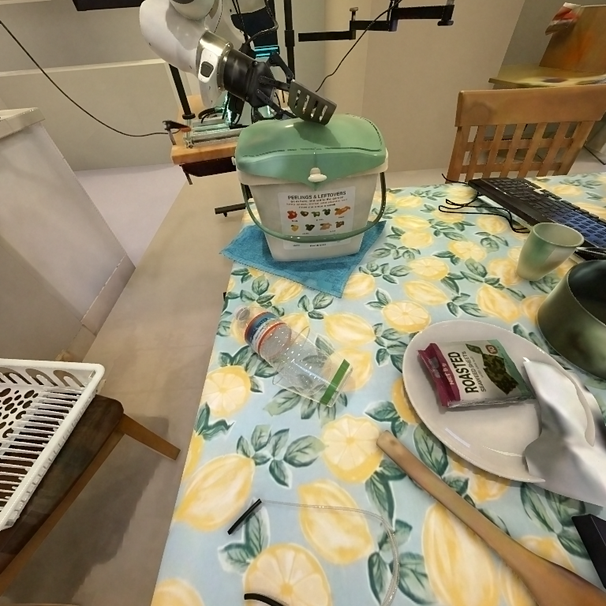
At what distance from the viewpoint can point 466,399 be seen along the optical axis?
13.08 inches

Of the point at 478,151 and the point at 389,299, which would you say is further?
the point at 478,151

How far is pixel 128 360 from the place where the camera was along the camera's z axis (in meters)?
1.334

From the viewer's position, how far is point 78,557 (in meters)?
0.838

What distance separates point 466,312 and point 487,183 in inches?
19.31

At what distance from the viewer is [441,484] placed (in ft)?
0.969

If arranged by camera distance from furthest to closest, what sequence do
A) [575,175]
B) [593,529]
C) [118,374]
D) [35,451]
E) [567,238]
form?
[118,374] → [575,175] → [35,451] → [567,238] → [593,529]

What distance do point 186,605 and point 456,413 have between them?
35.9 centimetres

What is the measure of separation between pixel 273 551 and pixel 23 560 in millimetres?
720

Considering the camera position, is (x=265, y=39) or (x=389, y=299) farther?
(x=265, y=39)

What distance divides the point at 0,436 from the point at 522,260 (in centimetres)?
124.7

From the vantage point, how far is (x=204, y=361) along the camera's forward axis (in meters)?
1.303

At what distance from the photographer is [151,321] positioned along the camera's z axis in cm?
150.4

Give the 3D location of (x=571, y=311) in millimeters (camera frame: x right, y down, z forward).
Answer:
(376, 12, 371)

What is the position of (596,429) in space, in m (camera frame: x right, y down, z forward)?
(0.345, 0.149, 0.311)

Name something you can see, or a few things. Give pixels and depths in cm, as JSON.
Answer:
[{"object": "kitchen utensil", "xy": [309, 106], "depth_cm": 39.2}, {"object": "chair", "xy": [106, 416], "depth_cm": 69.3}, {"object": "wooden utensil", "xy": [567, 589], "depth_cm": 23.6}, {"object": "white napkin", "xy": [569, 469], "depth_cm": 27.4}, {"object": "cream bin", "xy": [327, 195], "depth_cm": 47.5}]

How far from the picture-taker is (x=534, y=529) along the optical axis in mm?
274

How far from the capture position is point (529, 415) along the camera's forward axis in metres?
0.345
